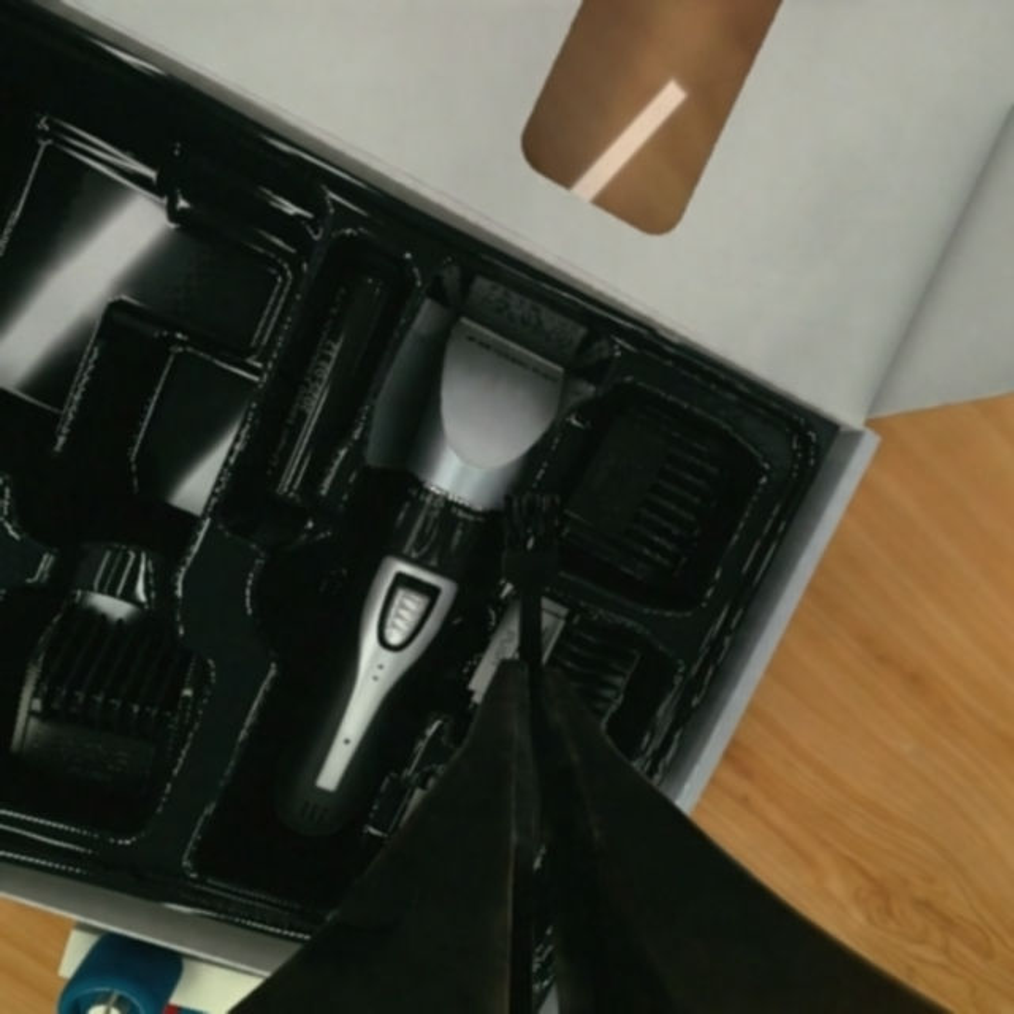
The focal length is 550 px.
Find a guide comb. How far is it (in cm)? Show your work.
Pixel: (78, 762)
Edges: (81, 783), (126, 637)
Size in pixels = sqrt((126 - 81)**2 + (783 - 637)**2) = 153 px
Real size ~ 4.7 cm
Distance = focal length * real size / size in pixels = 550 * 4.7 / 153 = 16.9 cm
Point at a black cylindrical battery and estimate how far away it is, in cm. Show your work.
Pixel: (350, 336)
Edges: (285, 500), (380, 274)
Size in pixels = sqrt((380 - 285)**2 + (500 - 274)**2) = 245 px
Real size ~ 6.7 cm
Distance = focal length * real size / size in pixels = 550 * 6.7 / 245 = 15.0 cm
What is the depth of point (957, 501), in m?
0.23
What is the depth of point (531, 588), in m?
0.12
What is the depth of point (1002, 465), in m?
0.23
